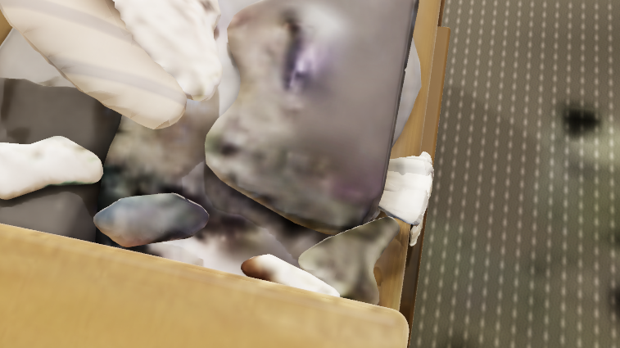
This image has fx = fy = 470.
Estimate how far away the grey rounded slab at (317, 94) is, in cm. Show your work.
Physical span ≈ 16.3 cm
Edge pixels: (240, 80), (398, 109)
Span in pixels = √((398 - 240)² + (109 - 80)²) = 161 px
Depth = focal length × physical span / span in pixels = 470 × 16.3 / 161 = 47.6 cm
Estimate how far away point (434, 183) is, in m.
0.938
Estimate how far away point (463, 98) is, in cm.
99.5
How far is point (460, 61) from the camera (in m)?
1.030
